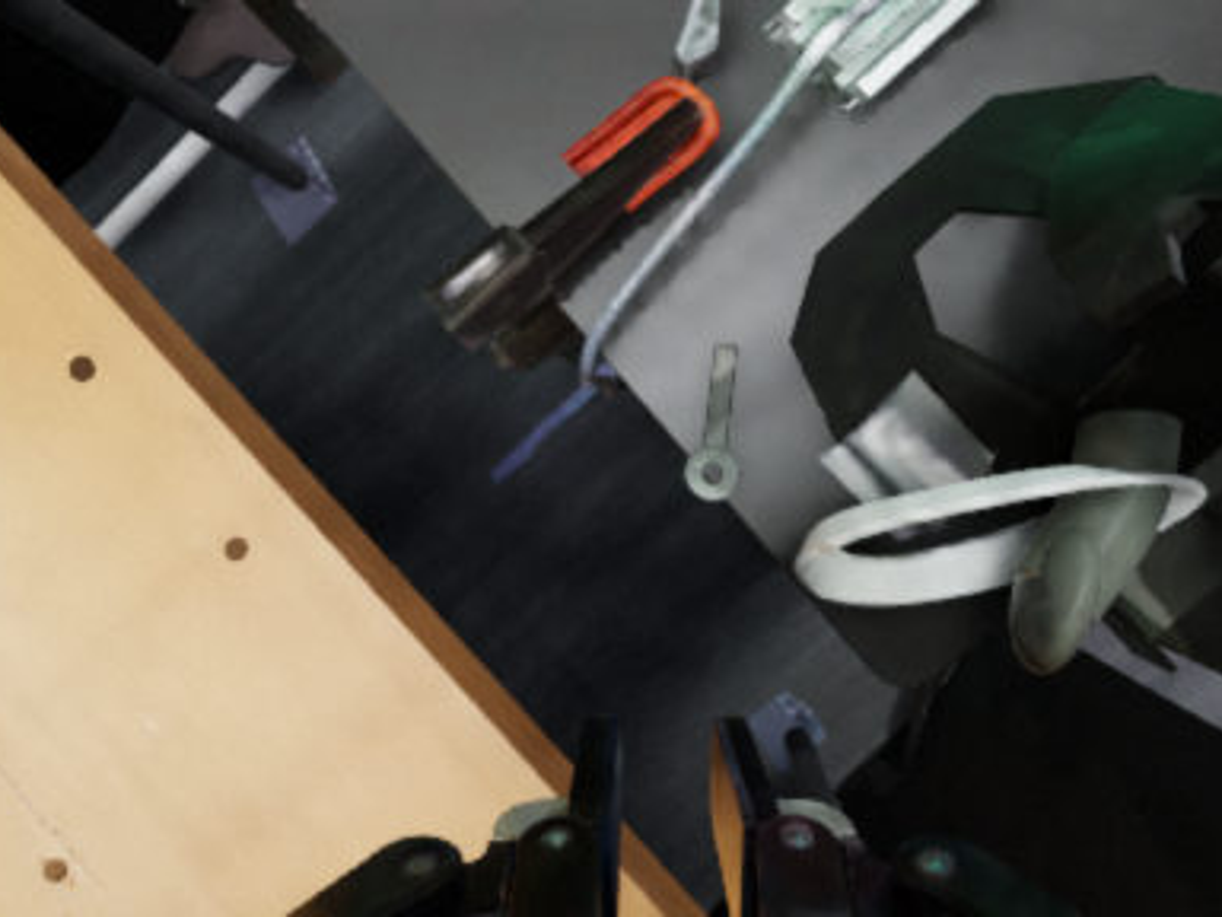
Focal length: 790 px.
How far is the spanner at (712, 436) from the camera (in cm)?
27.0
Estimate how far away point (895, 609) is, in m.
0.272
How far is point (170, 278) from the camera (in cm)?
115.4
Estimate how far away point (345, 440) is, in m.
1.146
